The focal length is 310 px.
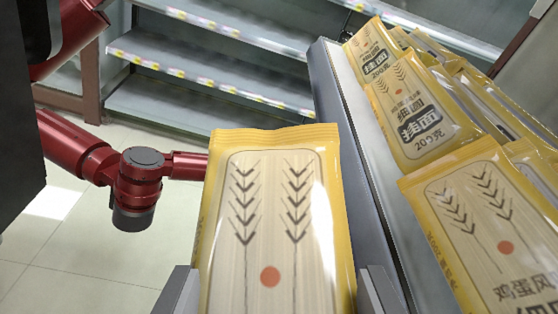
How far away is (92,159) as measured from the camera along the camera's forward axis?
16.81 inches

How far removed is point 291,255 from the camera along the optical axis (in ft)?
0.441

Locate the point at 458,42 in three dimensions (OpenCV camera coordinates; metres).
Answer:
(0.874, -0.559, 1.498)

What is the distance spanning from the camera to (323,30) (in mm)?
1851

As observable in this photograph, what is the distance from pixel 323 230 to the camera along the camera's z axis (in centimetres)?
14.3

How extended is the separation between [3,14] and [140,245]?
50.99 inches

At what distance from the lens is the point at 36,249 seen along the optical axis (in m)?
1.181

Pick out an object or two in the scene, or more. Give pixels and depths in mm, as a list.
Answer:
- yellow packet (371,47): 524 mm

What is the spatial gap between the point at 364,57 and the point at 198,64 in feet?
4.584

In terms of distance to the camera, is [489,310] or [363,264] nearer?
[489,310]

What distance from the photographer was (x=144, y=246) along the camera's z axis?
132.8cm

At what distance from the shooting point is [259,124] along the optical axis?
204.6 cm

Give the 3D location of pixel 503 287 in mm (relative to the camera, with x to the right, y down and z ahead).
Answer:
(132, 76, 180)

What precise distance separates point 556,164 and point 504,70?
0.487 meters

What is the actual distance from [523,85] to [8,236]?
66.56 inches

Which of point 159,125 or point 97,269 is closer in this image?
point 97,269

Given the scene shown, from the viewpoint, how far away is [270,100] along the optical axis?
1.706 m

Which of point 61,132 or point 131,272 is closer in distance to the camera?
point 61,132
